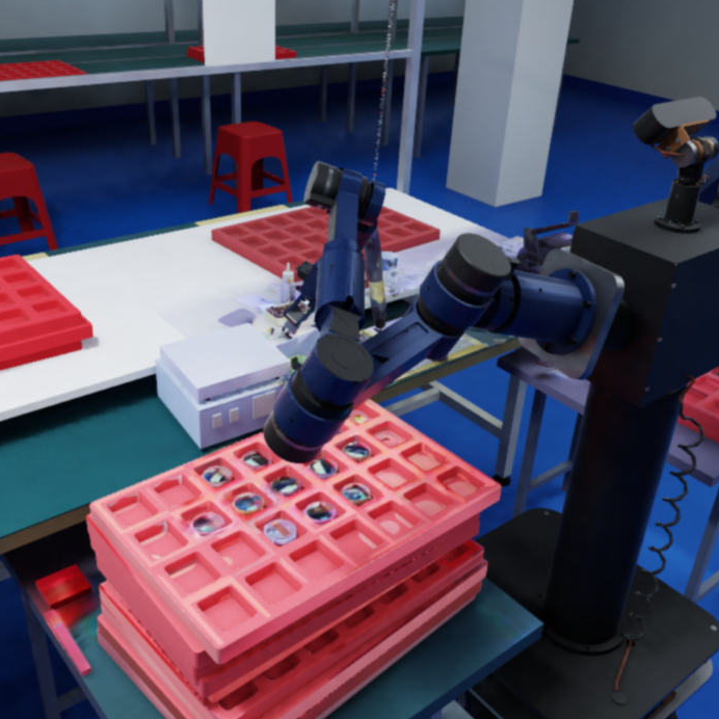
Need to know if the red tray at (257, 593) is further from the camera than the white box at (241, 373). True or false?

False.

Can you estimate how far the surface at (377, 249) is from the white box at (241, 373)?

Approximately 0.49 m.

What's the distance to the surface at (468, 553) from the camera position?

Approximately 1.41 m.

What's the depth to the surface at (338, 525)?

Approximately 1.24 m.

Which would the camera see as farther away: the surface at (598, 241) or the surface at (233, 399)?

The surface at (233, 399).

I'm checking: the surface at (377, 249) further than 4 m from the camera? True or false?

False.

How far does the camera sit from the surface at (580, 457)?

Approximately 1.52 m.

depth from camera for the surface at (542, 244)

Approximately 2.29 m.

